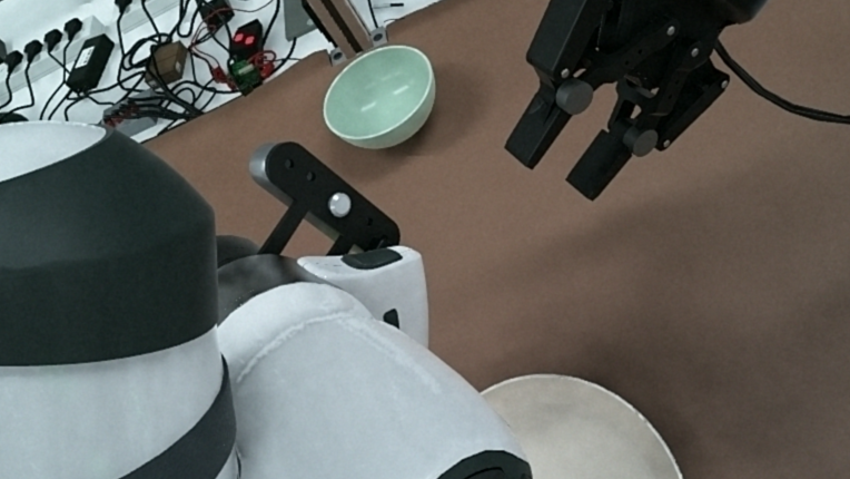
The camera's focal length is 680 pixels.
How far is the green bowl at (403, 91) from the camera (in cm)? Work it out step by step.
Real size ≈ 13.4 cm
Edges: (342, 138), (424, 55)
Size in pixels = √((424 − 342)² + (138 − 55)²) = 117 px
Depth = focal length × real size ÷ size in pixels = 680 × 13.4 ÷ 117 = 77.9 cm
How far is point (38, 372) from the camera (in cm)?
14.7
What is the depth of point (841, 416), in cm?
47.0
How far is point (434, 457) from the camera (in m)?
0.180
